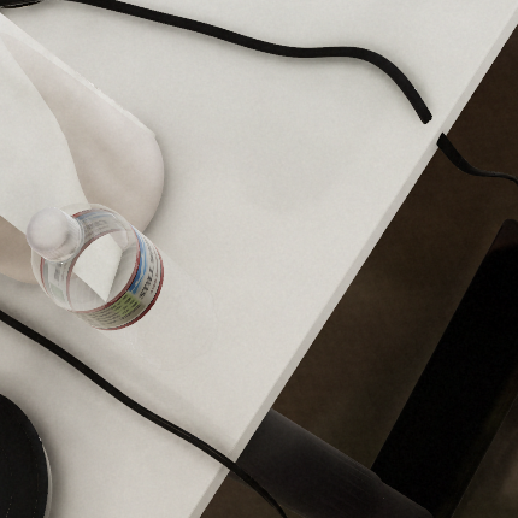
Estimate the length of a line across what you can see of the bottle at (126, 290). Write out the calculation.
Real size ~ 6.2 cm
Edges: (98, 331), (157, 247)
Size in pixels = sqrt((157 - 98)**2 + (331 - 247)**2) = 103 px
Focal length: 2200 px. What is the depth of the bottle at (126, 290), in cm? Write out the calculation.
Depth = focal length * real size / size in pixels = 2200 * 6.2 / 103 = 132.4 cm
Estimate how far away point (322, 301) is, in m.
1.381
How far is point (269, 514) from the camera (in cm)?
216.4
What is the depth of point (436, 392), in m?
2.087
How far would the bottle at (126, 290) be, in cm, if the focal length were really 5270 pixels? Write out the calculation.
Depth = focal length * real size / size in pixels = 5270 * 6.2 / 103 = 317.2 cm
